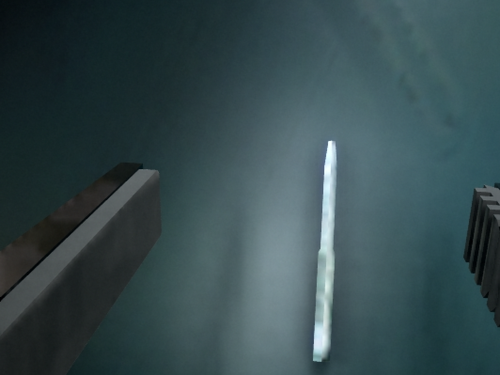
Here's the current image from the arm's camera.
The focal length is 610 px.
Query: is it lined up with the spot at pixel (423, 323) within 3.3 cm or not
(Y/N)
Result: N
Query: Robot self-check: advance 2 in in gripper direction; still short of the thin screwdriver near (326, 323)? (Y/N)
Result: Y
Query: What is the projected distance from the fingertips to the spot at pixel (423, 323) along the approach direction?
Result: Estimated 2.7 in.
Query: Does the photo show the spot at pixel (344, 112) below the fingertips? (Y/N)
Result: N.
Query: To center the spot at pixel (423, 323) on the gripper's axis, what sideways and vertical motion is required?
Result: Shift 1.2 in right and 2.4 in down.
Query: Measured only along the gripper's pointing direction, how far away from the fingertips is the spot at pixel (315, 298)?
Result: That'd be 2.8 in.
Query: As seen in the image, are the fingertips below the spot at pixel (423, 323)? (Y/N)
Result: N.
